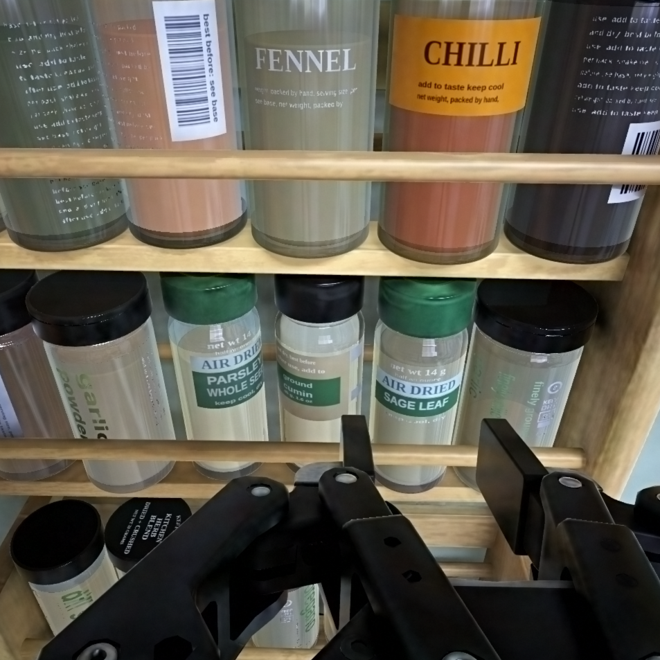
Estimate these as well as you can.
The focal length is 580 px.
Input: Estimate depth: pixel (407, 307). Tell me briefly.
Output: 22.7 centimeters.
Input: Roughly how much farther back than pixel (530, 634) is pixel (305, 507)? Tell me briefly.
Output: 3.7 centimeters farther.
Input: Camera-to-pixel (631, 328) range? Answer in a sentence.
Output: I'd estimate 21.8 centimeters.
